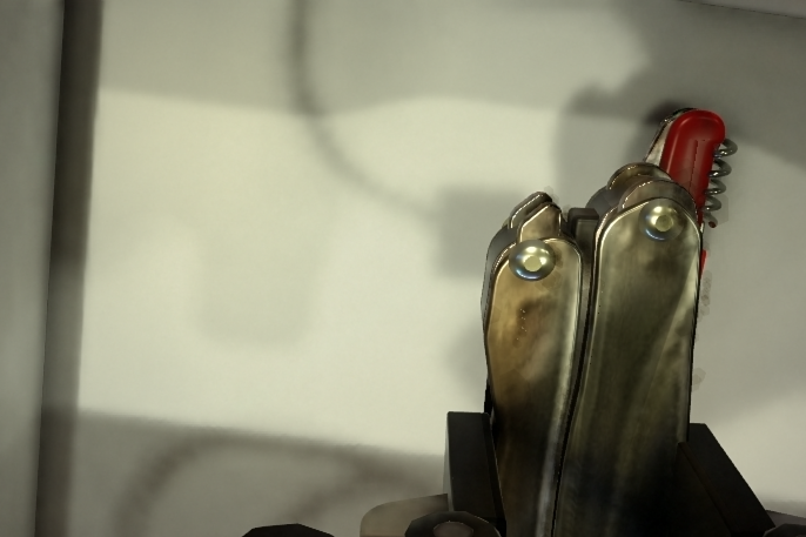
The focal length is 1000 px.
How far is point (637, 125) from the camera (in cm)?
31.7
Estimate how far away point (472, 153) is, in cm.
31.7
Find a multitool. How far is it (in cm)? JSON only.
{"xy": [622, 410], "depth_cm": 15.4}
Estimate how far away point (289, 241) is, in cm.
32.2
